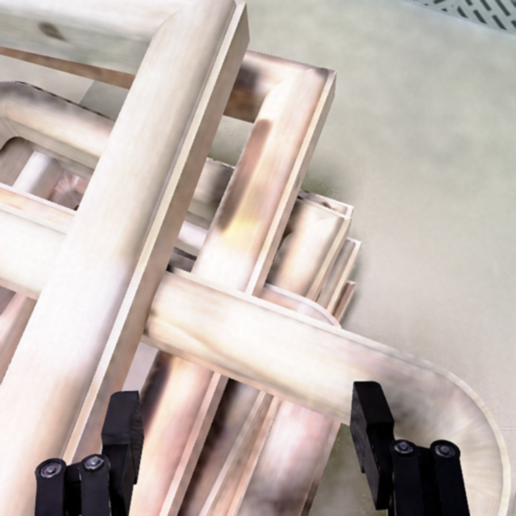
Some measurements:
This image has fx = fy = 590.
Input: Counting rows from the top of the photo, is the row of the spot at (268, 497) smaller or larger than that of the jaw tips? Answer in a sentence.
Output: The row number is larger for the spot at (268, 497).
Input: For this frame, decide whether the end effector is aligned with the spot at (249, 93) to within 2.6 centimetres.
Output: No.
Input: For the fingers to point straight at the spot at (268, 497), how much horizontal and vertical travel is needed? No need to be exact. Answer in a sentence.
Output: For a straight-on approach to the spot at (268, 497), shift the end effector 1 centimetre to the right and 12 centimetres down.
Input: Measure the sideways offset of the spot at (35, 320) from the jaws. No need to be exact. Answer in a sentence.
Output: The lateral shift required before the jaws line up with the spot at (35, 320) is 8 centimetres to the left.
